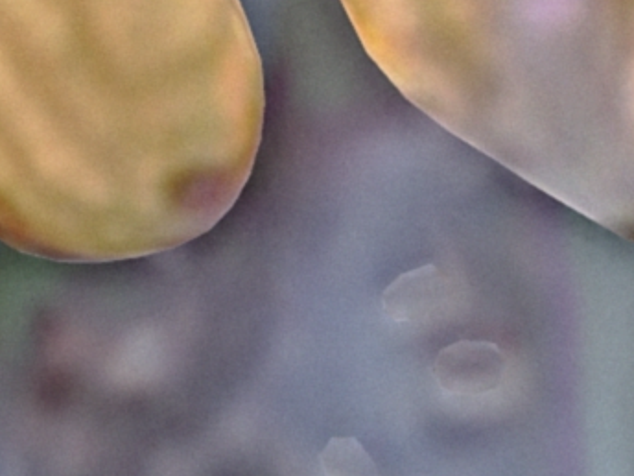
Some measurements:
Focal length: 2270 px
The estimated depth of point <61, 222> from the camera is 0.268 metres.
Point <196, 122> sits 0.265 metres from the camera.
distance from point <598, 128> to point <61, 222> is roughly 0.065 metres
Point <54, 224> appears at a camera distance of 0.268 metres.
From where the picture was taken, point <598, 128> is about 0.272 metres away.
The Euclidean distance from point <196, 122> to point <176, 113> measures 0.003 metres.
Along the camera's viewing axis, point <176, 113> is 0.263 metres out.
